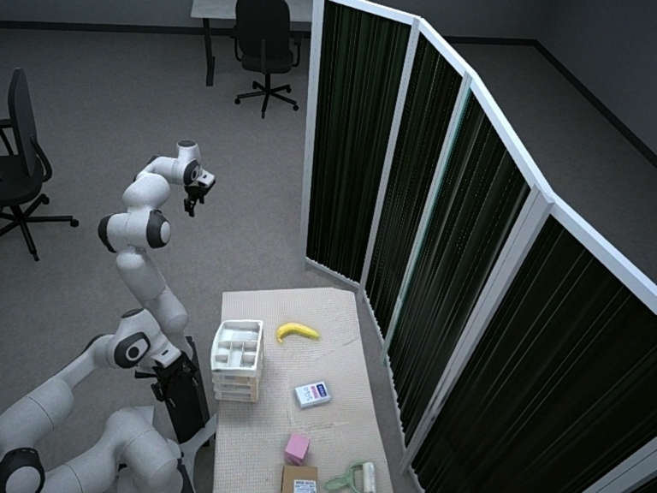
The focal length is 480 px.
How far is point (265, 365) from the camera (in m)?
1.940
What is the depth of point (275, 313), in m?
2.127
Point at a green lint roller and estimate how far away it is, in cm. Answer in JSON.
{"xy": [369, 478], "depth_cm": 162.4}
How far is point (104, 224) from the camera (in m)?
1.449
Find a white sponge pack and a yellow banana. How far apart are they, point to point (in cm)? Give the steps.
White sponge pack: pixel (300, 393), depth ≈ 184.5 cm
Yellow banana: pixel (294, 325), depth ≈ 204.8 cm
Offset in the image plane ≈ 23.1 cm
Depth offset = 204.8 - 184.5 = 20.3 cm
Distance = sqrt(offset in the image plane^2 + depth offset^2) = sqrt(23.1^2 + 20.3^2) = 30.8 cm
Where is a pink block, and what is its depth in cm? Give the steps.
Position in the image: (297, 453)
Edges: (291, 463), (302, 436)
Size in pixels = sqrt((302 - 291)^2 + (463 - 436)^2) = 29 px
Actual size ≈ 9.9 cm
Depth = focal length * actual size / size in pixels = 480 * 9.9 / 29 = 163.9 cm
